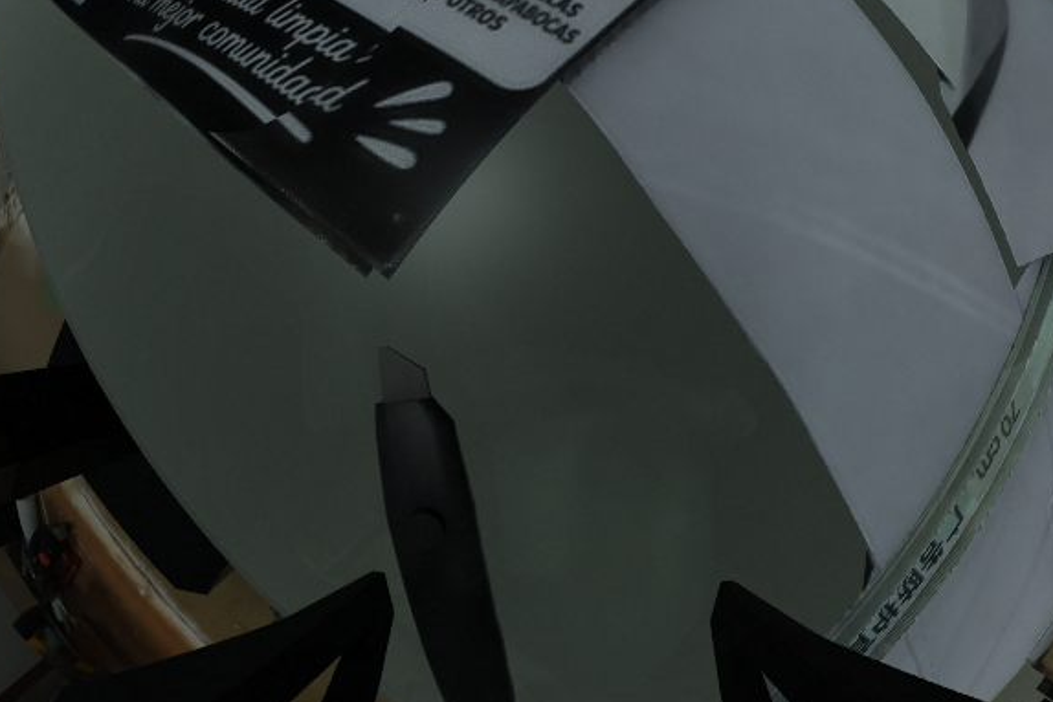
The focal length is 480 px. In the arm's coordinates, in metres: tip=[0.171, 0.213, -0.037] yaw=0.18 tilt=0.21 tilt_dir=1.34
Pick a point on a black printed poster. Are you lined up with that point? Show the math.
Black printed poster: at (199, 19)
Going straight down, the gripper lands at: (542, 519)
Gap right in the image ~ -0.140 m
Gap up in the image ~ 0.184 m
Image right, in the arm's axes = (cos(yaw), sin(yaw)) = (cos(0.18), sin(0.18)) = (0.984, 0.179)
Image up, in the arm's axes = (-sin(yaw), cos(yaw)) = (-0.179, 0.984)
Move = gap right * image right + gap up * image up = -0.140 * (0.984, 0.179) + 0.184 * (-0.179, 0.984) = (-0.171, 0.156) m
Goal = tip + move = (0.171, 0.213) + (-0.171, 0.156) = (0.000, 0.369) m
Length of the move = sqrt((-0.171)**2 + 0.156**2) = 0.231 m
Lined up (within 0.02 m)? 0.231 >= 0.02, so no
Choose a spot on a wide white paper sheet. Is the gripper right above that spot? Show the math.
Wide white paper sheet: at (916, 268)
Going straight down, the gripper lands at: (542, 519)
Gap right in the image ~ 0.142 m
Gap up in the image ~ 0.088 m
Image right, in the arm's axes = (cos(yaw), sin(yaw)) = (cos(0.18), sin(0.18)) = (0.984, 0.179)
Image up, in the arm's axes = (-sin(yaw), cos(yaw)) = (-0.179, 0.984)
Move = gap right * image right + gap up * image up = 0.142 * (0.984, 0.179) + 0.088 * (-0.179, 0.984) = (0.124, 0.112) m
Goal = tip + move = (0.171, 0.213) + (0.124, 0.112) = (0.295, 0.325) m
Length of the move = sqrt(0.124**2 + 0.112**2) = 0.167 m
Lined up (within 0.02 m)? 0.167 >= 0.02, so no
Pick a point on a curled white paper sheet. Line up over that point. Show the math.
Curled white paper sheet: at (1019, 79)
Going straight down, the gripper lands at: (542, 519)
Gap right in the image ~ 0.236 m
Gap up in the image ~ 0.199 m
Image right, in the arm's axes = (cos(yaw), sin(yaw)) = (cos(0.18), sin(0.18)) = (0.984, 0.179)
Image up, in the arm's axes = (-sin(yaw), cos(yaw)) = (-0.179, 0.984)
Move = gap right * image right + gap up * image up = 0.236 * (0.984, 0.179) + 0.199 * (-0.179, 0.984) = (0.197, 0.238) m
Goal = tip + move = (0.171, 0.213) + (0.197, 0.238) = (0.368, 0.451) m
Length of the move = sqrt(0.197**2 + 0.238**2) = 0.309 m
Lined up already (within 0.02 m)? 0.309 >= 0.02, so no
